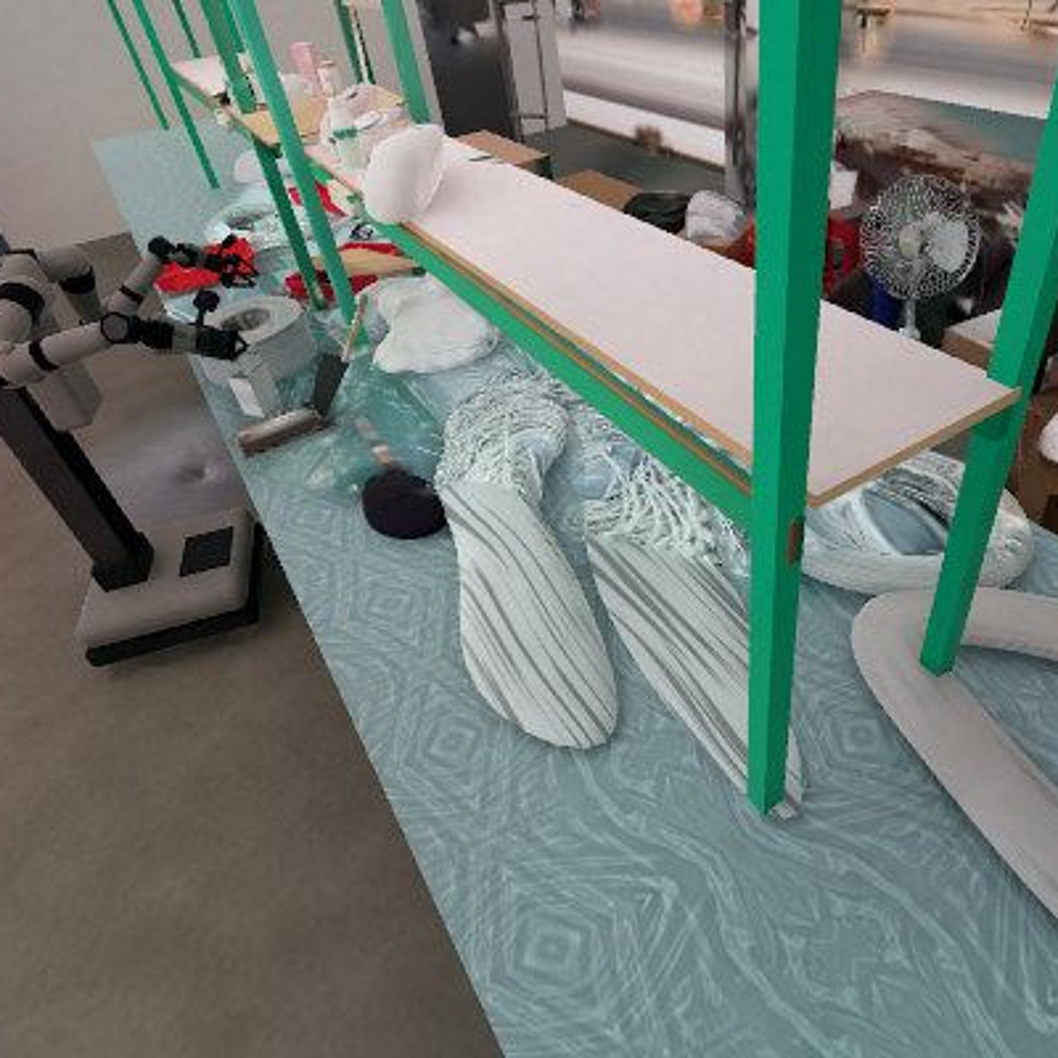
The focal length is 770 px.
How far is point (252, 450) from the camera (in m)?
1.861
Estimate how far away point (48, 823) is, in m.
1.984
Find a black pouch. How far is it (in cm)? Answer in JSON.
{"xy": [392, 495], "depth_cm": 163.7}
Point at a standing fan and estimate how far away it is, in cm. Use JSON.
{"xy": [884, 260], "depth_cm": 237.8}
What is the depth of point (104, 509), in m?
2.233
